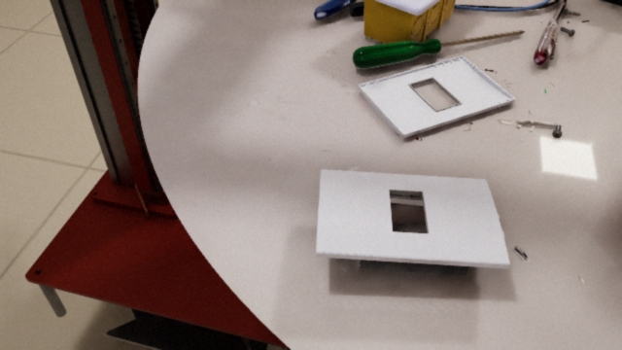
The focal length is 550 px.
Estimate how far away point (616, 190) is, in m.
0.43
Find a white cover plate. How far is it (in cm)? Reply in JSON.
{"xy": [344, 194], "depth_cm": 37.6}
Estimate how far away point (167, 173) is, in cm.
43.7
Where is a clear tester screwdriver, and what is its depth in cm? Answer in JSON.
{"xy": [550, 44], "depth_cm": 55.5}
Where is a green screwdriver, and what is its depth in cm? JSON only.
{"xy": [416, 49], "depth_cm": 54.3}
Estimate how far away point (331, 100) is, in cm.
50.8
